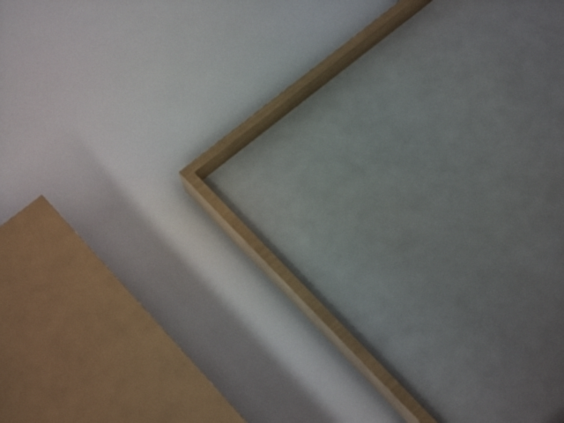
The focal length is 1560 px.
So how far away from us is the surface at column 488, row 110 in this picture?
16.4 in
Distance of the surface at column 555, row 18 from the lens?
16.9 in
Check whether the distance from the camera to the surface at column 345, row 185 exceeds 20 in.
nope
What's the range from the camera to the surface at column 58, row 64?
17.6 in
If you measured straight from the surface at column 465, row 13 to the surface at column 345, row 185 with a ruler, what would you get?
2.5 in
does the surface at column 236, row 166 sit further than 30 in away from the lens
nope
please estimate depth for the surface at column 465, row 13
17.0 in
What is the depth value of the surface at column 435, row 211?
15.9 in
